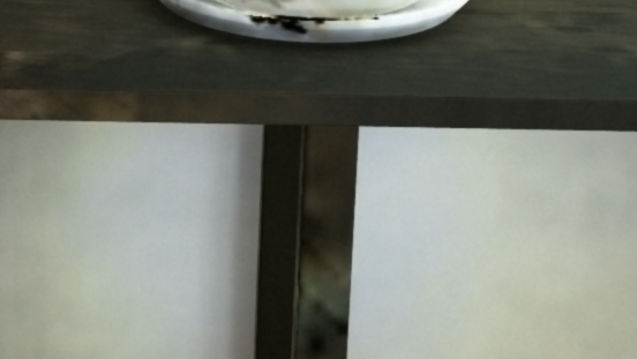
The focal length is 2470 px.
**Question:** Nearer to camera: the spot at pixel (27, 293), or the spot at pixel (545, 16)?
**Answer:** spot at pixel (545, 16)

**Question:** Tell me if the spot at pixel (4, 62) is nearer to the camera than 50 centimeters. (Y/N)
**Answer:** N

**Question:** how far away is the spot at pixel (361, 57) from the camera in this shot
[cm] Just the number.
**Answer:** 117

